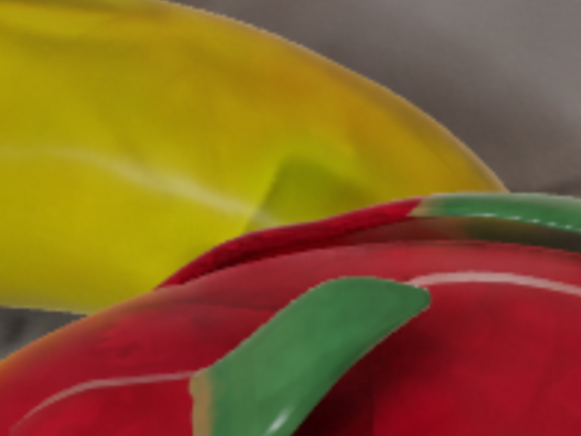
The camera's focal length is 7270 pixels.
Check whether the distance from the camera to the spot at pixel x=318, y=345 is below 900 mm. Yep
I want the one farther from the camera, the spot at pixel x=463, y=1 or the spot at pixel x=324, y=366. The spot at pixel x=463, y=1
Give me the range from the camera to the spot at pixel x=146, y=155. 693 mm
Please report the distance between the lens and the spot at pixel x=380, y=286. 577 mm
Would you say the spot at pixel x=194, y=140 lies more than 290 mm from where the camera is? Yep
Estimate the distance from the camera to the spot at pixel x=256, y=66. 698 mm
